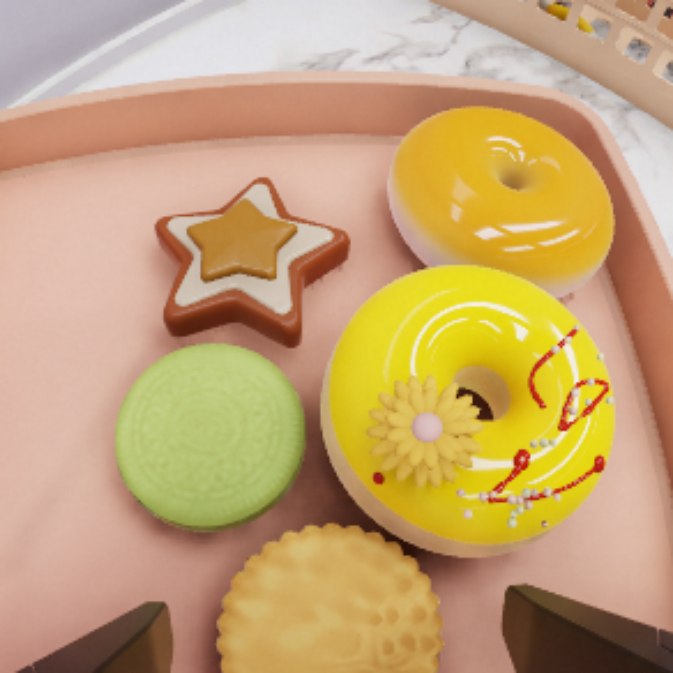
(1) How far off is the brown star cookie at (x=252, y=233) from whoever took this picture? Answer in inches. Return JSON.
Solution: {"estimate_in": 5.8}
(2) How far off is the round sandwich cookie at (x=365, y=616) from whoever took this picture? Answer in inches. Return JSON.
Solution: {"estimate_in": 4.2}
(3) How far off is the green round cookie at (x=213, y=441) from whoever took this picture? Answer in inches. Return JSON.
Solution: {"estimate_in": 5.1}
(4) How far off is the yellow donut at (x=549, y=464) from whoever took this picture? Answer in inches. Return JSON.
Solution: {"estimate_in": 4.2}
